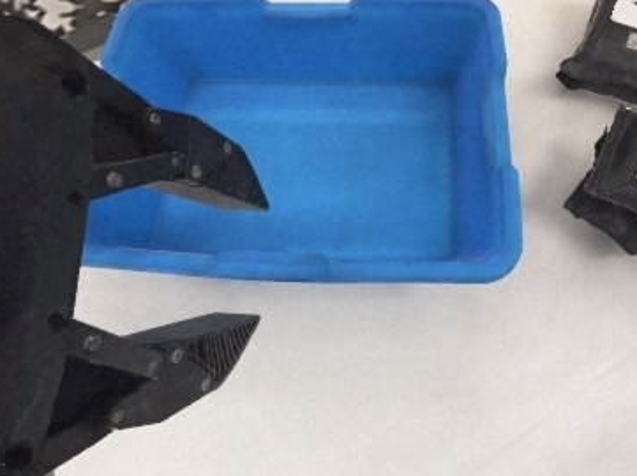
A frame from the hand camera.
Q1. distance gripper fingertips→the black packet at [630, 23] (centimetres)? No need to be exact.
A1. 36

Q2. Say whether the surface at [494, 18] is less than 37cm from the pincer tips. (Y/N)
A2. Y

